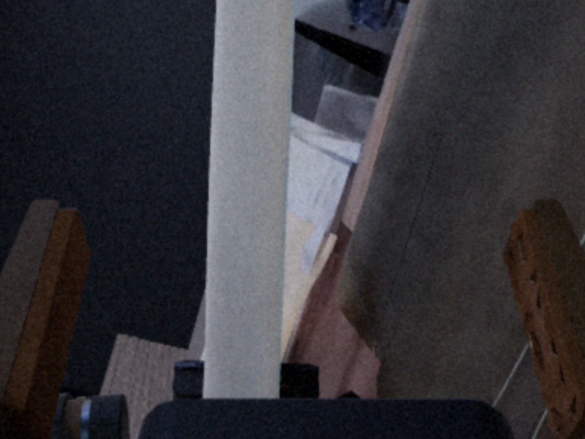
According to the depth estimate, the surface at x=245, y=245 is 17.3 cm from the camera.
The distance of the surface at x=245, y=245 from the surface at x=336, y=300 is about 56.7 cm.
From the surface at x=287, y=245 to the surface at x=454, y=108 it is 104.6 cm.
